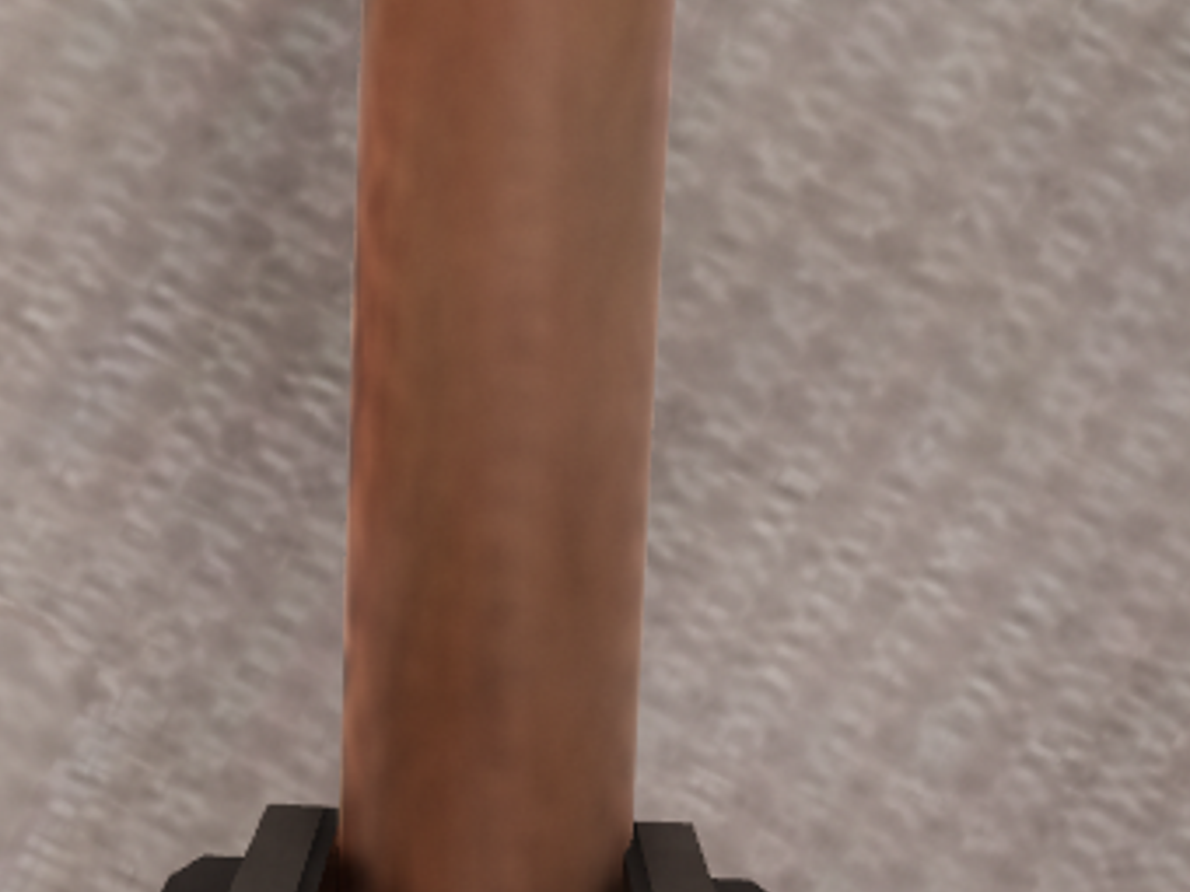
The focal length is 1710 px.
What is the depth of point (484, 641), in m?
0.131
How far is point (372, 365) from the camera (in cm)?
13.4
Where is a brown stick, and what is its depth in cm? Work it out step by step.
Pixel: (456, 8)
Opposite edges: (350, 411), (654, 420)
Size in the image = sqrt((654 - 350)^2 + (420 - 411)^2) = 304 px
Actual size ≈ 2.4 cm
Distance = focal length * actual size / size in the image = 1710 * 2.4 / 304 = 13.5 cm
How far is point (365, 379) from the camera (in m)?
0.135
